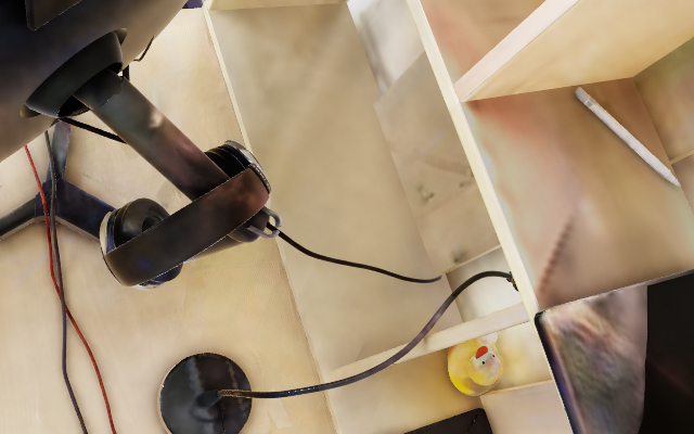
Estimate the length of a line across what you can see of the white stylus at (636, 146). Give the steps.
Physical size ≈ 14.4 cm
Edge pixels: (575, 89), (680, 187)
Apparent size = √((680 - 575)² + (187 - 89)²) = 144 px
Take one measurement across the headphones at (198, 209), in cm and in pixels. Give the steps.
Physical size ≈ 18.7 cm
Edge pixels: (106, 267), (263, 169)
Apparent size = √((263 - 106)² + (267 - 169)²) = 185 px
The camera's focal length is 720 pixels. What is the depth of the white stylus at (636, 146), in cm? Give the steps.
Depth = focal length · physical size / apparent size = 720 · 14.4 / 144 = 72.0 cm
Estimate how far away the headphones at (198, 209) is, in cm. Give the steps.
Depth = focal length · physical size / apparent size = 720 · 18.7 / 185 = 72.8 cm
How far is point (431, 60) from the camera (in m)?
0.65
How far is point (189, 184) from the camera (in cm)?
70.4
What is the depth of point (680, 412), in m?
0.60
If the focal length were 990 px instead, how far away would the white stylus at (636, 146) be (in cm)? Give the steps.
Depth = focal length · physical size / apparent size = 990 · 14.4 / 144 = 99.0 cm
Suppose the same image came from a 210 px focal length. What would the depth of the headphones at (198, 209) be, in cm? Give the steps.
Depth = focal length · physical size / apparent size = 210 · 18.7 / 185 = 21.2 cm
